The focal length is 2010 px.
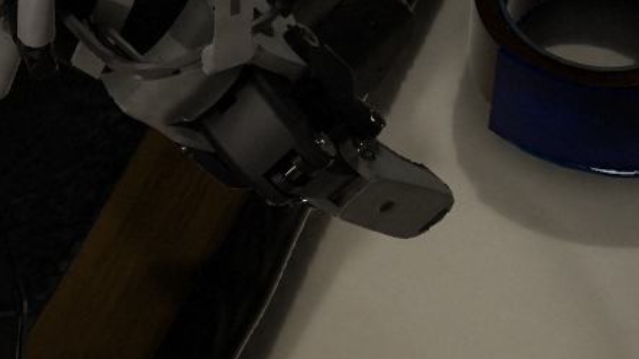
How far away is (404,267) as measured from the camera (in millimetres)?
724

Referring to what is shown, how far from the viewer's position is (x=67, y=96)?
0.711m

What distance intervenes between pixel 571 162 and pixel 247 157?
0.750ft

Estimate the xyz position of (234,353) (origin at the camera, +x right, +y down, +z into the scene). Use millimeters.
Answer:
(-29, 58, 675)

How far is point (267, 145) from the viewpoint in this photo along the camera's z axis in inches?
21.09

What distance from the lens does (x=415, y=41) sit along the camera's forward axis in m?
0.774

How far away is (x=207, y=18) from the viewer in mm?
519

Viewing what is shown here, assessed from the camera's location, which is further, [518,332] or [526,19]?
[526,19]

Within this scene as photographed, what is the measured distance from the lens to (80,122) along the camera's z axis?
0.706 meters

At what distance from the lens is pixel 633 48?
76.8 centimetres

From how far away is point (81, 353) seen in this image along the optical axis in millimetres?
659

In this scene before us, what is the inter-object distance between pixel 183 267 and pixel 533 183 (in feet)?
0.473

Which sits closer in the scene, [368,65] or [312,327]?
[368,65]

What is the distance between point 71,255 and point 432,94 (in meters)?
0.162

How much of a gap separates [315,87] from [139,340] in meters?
0.144

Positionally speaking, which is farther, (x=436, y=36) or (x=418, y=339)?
(x=436, y=36)

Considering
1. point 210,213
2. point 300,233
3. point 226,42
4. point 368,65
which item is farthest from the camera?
point 300,233

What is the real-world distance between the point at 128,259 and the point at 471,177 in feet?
0.459

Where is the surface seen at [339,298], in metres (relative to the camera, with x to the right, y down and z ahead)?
(0.007, 0.043, 0.719)

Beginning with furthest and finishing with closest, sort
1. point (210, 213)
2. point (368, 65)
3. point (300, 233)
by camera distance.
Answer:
1. point (300, 233)
2. point (210, 213)
3. point (368, 65)

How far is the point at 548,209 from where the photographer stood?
73.4 centimetres

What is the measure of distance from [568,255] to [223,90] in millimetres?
232

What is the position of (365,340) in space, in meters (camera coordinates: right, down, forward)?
(0.016, 0.057, 0.710)
